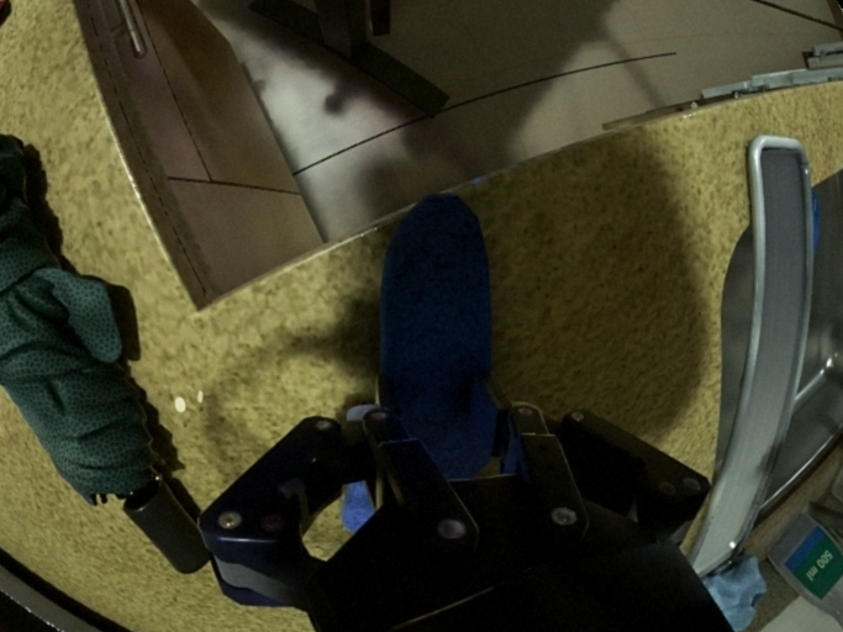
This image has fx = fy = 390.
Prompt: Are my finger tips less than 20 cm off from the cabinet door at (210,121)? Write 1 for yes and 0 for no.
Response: 0

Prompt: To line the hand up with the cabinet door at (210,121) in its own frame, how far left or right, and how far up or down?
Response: left by 21.4 cm, then up by 19.9 cm

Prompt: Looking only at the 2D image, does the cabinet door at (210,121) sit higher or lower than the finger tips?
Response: higher

